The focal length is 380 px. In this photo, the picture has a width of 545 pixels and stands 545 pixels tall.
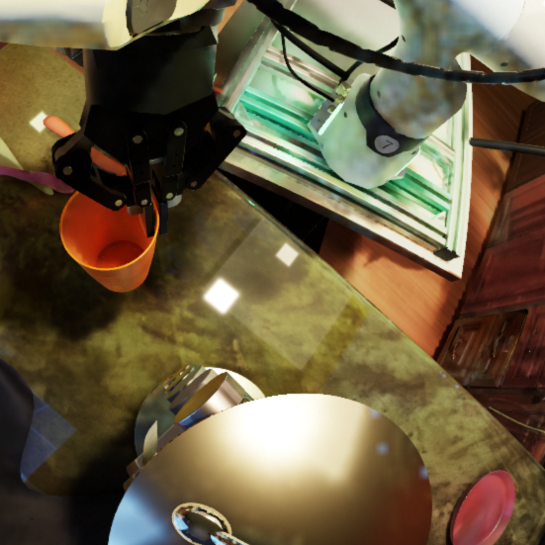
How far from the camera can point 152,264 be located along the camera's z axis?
49.5 cm

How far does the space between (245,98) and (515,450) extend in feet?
2.854

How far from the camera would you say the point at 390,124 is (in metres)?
0.452

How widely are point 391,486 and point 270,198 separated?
0.957 meters

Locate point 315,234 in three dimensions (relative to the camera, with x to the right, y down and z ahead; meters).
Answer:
(0.124, -0.109, 1.091)

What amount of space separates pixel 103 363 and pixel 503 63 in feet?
1.945

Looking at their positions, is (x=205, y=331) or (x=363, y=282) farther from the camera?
(x=363, y=282)

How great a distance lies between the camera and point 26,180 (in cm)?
45.3

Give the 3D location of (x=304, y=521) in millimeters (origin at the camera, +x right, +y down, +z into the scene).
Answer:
(17, 120, 155)

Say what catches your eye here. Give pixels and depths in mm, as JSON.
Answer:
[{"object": "pink plate", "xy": [489, 512], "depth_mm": 581}, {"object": "cabinet door", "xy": [507, 275], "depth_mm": 1481}]

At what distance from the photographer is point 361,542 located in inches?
6.34

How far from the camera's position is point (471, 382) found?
4.198ft

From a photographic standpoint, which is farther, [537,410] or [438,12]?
[537,410]

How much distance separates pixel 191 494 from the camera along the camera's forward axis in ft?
0.487

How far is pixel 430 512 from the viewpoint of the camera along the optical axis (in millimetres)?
188

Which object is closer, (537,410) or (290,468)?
(290,468)

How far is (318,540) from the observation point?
0.505 ft

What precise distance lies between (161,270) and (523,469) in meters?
0.846
